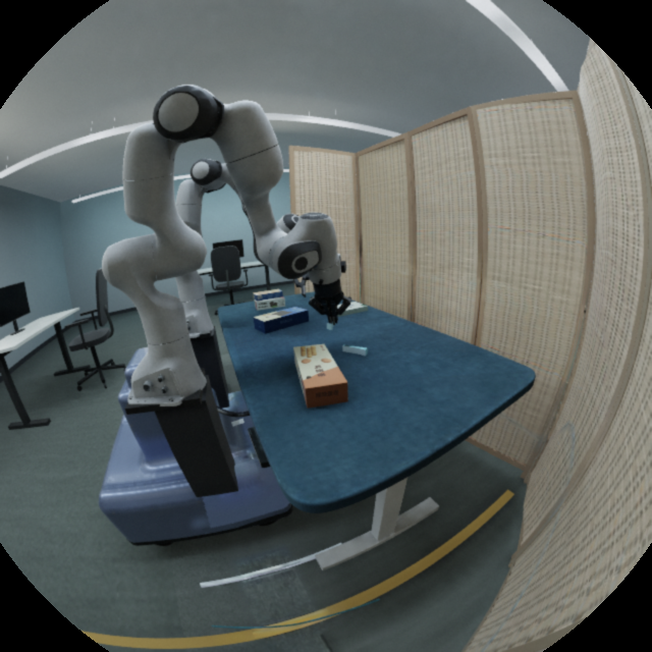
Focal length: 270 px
| the spot at pixel (533, 305) z-depth | 85.4 cm. |
| depth offset the spot at pixel (500, 448) relative to the spot at pixel (500, 214) | 19.6 cm. |
| the spot at pixel (359, 468) vs the spot at pixel (511, 447) farther | The spot at pixel (511, 447). |
| more distant of the spot at pixel (343, 215) / the spot at pixel (325, 321) | The spot at pixel (343, 215). |
| point-to-point distance the spot at pixel (325, 321)–the spot at pixel (500, 214) | 87.4 cm. |
